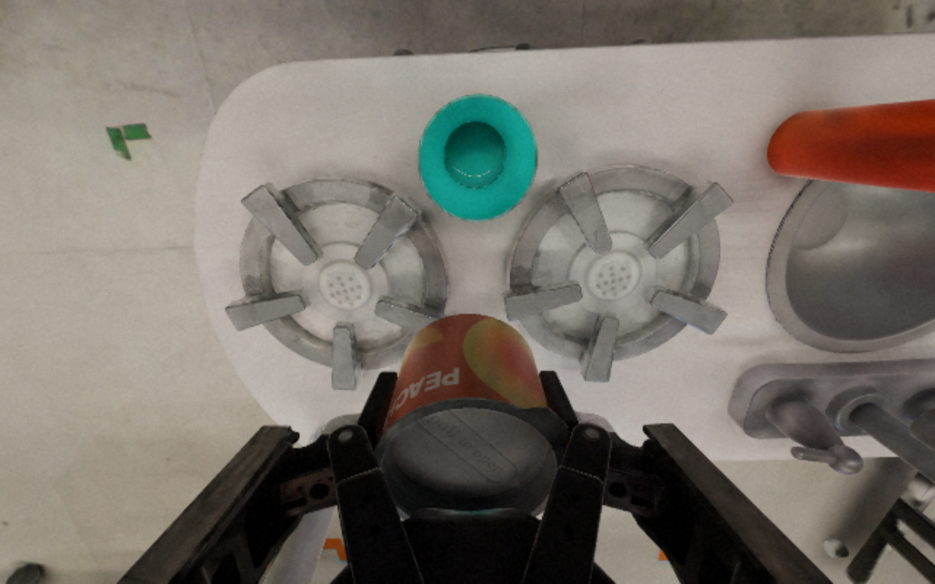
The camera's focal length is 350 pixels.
open gripper how much for the teal cup in m? -> 0.049
Quick one: depth of the teal cup in m? -> 0.206
Distance, the faucet handle at (821, 435) to the faucet at (915, 453) in m? -> 0.047
depth of the peach can at (459, 356)
In m, please. -> 0.128
